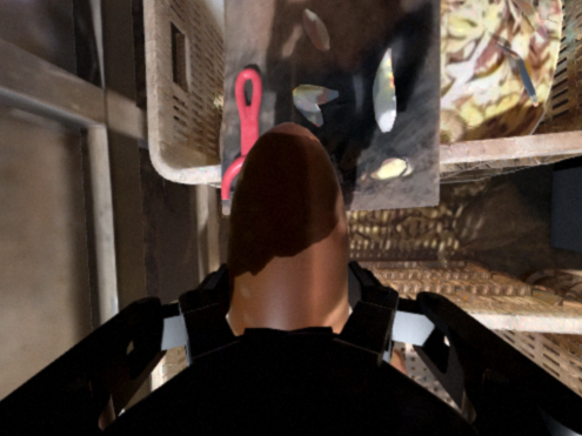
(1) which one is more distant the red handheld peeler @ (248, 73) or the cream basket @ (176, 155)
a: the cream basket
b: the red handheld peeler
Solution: a
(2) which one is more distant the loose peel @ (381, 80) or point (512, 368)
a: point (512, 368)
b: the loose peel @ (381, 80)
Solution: b
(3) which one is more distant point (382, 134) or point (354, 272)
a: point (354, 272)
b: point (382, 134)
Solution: b
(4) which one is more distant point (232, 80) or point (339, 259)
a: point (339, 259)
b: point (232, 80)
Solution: b
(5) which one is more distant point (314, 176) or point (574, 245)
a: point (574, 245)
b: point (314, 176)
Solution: a
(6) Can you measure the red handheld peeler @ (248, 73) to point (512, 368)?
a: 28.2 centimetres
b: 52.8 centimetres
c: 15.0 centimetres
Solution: a
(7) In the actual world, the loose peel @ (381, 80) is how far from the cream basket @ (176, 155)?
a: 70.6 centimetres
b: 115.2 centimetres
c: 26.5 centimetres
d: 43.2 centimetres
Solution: c
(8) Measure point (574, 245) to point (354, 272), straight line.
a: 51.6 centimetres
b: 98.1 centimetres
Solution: a
